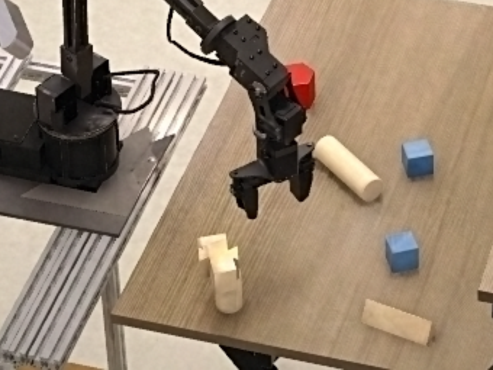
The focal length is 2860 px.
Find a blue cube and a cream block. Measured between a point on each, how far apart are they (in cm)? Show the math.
Blue cube: pixel (405, 247), depth ≈ 315.8 cm
Cream block: pixel (218, 254), depth ≈ 308.9 cm
Difference across the image ≈ 20.5 cm
Depth difference = 315.8 - 308.9 = 6.9 cm
Straight-line distance = √(difference across the image² + depth difference²) = √(20.5² + 6.9²) = 21.6 cm
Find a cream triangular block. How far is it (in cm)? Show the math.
Pixel: (387, 321)
Edges: (364, 310), (433, 335)
Size in pixels = √((433 - 364)² + (335 - 310)²) = 73 px
True size ≈ 8.2 cm
Depth = focal length × true size / size in pixels = 2860 × 8.2 / 73 = 321.3 cm
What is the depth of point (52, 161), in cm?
328.5
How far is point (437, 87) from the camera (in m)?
3.42
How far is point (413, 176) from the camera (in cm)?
329.3
